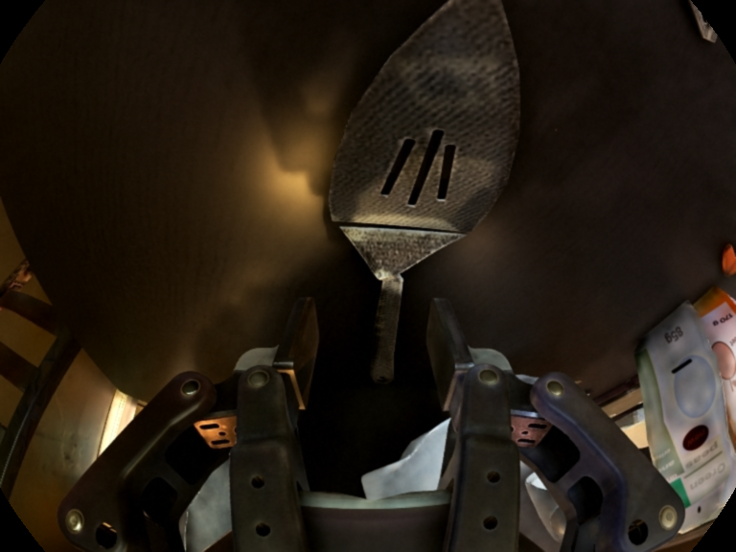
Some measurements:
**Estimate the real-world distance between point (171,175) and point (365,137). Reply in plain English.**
The direct distance between point (171,175) and point (365,137) works out to 3.4 inches.

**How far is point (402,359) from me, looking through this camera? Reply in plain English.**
Seen from the camera, point (402,359) lies at a depth of 8.5 inches.

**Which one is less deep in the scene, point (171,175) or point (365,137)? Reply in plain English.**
The nearer to the camera, of point (171,175) and point (365,137), is point (365,137).

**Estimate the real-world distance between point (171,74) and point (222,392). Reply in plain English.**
Measured point to point, point (171,74) and point (222,392) are 4.2 inches apart.

